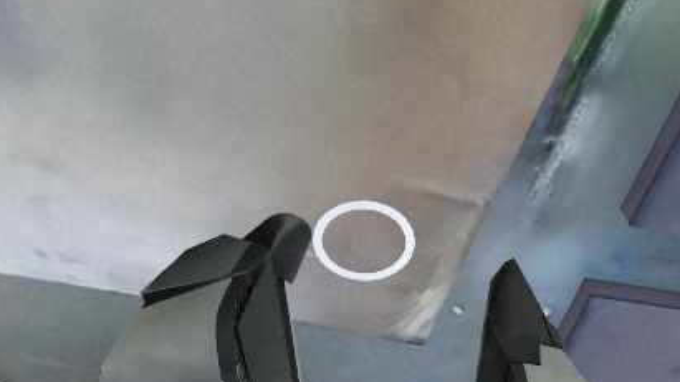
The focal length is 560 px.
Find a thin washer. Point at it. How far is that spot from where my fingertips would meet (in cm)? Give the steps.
Where the fingertips would meet: at (397, 286), depth ≈ 13.3 cm
Thin washer: at (394, 214), depth ≈ 13.9 cm
Forward = object depth − fingertip depth = 13.9 − 13.3 = 0.6 cm
Right of the fingertips ≈ -0.1 cm
Down from the fingertips ≈ -1.7 cm
Total distance = √(forward² + right² + down²) = √(0.6² + (-0.1)² + (-1.7)²) = 1.8 cm
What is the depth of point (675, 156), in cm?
14.6
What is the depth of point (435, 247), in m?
0.148
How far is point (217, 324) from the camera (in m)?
0.084
